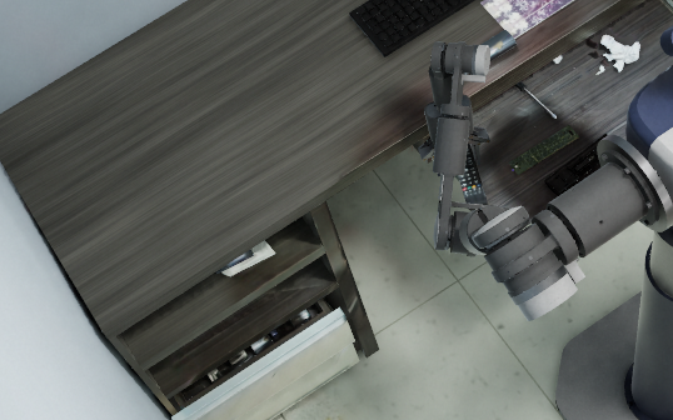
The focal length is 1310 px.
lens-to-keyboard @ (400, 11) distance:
2.80 m
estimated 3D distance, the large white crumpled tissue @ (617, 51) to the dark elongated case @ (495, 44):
0.28 m
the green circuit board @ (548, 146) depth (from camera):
2.73 m
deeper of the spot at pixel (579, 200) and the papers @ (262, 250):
the papers @ (262, 250)
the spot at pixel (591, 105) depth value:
2.77 m
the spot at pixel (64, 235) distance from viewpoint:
2.70 m
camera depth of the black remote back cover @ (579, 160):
2.71 m
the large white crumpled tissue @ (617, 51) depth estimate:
2.79 m
